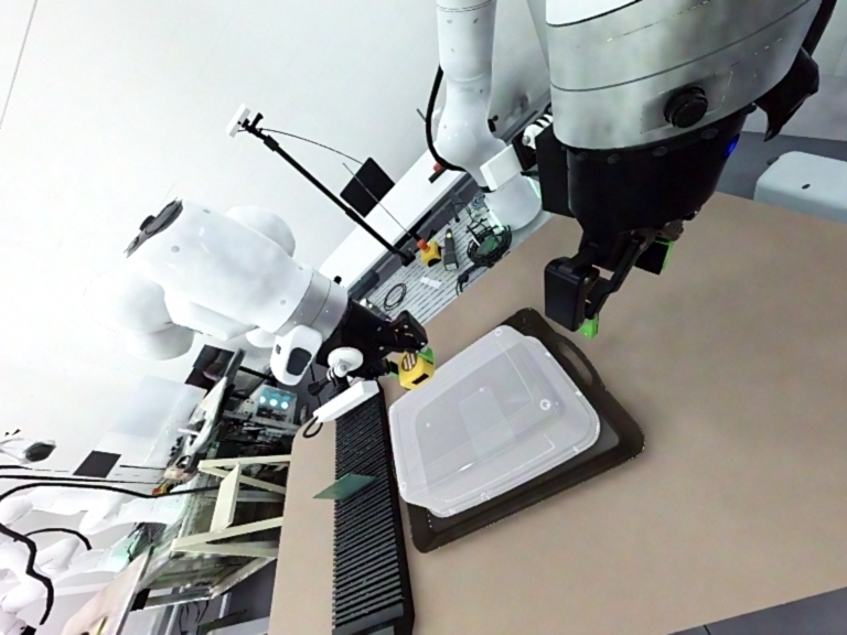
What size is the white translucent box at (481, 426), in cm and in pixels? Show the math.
Real size: about 31.5 cm
Edges: (398, 483), (564, 372)
Apparent size = sqrt((564 - 398)^2 + (483 - 372)^2) = 200 px
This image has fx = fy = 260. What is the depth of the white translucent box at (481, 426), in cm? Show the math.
Distance from the camera = focal length * real size / apparent size = 260 * 31.5 / 200 = 41.0 cm
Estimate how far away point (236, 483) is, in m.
1.454
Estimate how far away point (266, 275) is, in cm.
24.5
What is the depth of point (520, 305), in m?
0.554
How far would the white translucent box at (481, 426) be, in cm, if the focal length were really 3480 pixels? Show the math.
Distance from the camera = focal length * real size / apparent size = 3480 * 31.5 / 200 = 548.1 cm
